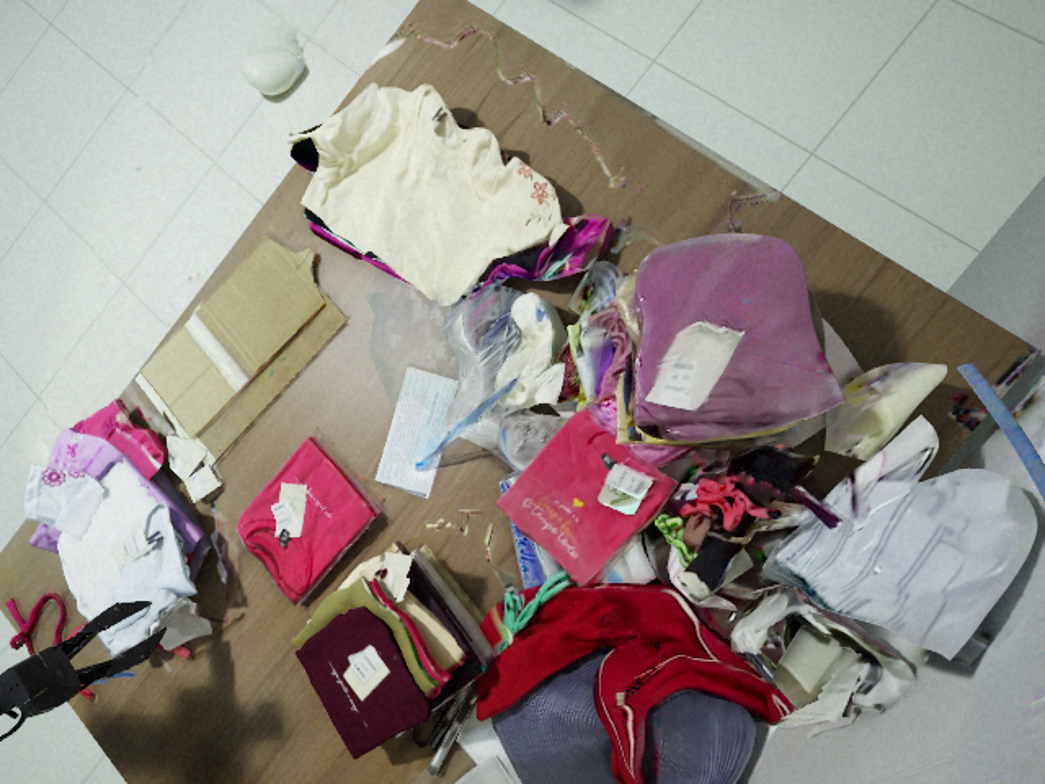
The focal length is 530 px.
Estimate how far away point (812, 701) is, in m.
0.63
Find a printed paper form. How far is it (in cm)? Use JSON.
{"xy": [413, 481], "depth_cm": 92.4}
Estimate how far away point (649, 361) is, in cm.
68.5
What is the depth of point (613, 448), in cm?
78.2
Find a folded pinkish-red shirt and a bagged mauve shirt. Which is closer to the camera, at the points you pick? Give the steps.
Folded pinkish-red shirt: at (559, 494), depth ≈ 82.4 cm
Bagged mauve shirt: at (751, 291), depth ≈ 66.1 cm
Comparison: 66.1 < 82.4
Closer: bagged mauve shirt
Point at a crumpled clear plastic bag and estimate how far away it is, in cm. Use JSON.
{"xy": [412, 342], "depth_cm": 91.5}
